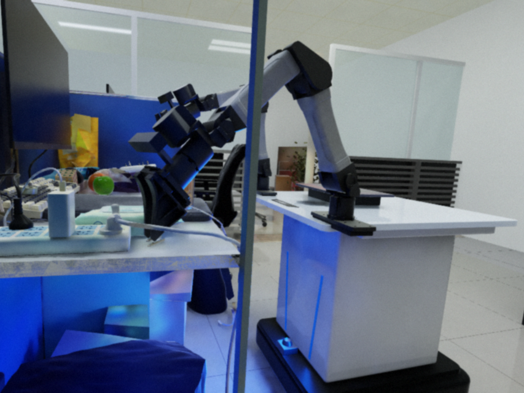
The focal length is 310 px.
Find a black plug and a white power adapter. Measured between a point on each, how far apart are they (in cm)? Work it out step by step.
Black plug: pixel (19, 217), depth ≈ 54.6 cm
White power adapter: pixel (61, 202), depth ≈ 50.1 cm
Difference across the image ≈ 10.2 cm
Depth difference = 54.6 - 50.1 = 4.5 cm
Total distance = √(difference across the image² + depth difference²) = √(10.2² + 4.5²) = 11.1 cm
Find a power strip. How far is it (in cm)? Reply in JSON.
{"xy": [19, 241], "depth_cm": 49.4}
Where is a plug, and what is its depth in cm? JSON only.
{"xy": [110, 230], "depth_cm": 53.2}
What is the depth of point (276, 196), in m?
1.307
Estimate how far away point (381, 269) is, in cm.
105.5
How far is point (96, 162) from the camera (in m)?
1.470
